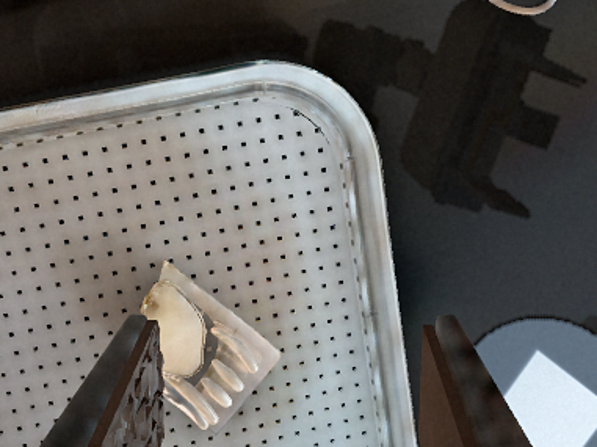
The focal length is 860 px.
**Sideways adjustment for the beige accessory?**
Left: 39 millimetres

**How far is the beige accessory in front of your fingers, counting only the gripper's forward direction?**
108 millimetres

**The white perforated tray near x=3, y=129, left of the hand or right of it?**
Left

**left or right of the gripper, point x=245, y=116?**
Left

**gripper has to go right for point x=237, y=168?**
No

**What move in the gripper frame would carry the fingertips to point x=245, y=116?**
Left: 17 millimetres / up: 34 millimetres / forward: 120 millimetres

